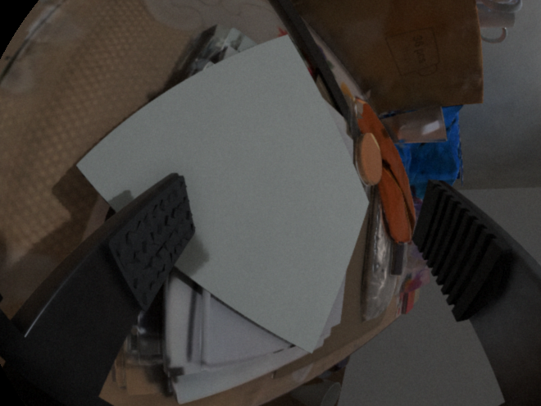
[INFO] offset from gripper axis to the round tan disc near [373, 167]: Right: 116 millimeters / down: 80 millimeters.
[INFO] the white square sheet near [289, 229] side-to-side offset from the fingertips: Left: 11 millimeters.
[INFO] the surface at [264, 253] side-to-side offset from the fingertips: Left: 26 millimeters.
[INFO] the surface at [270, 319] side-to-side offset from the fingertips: Left: 23 millimeters.
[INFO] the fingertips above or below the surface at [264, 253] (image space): Above.
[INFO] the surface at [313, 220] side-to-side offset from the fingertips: Right: 7 millimeters.
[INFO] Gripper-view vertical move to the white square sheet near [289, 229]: Down.
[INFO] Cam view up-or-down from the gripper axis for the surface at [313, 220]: Down.
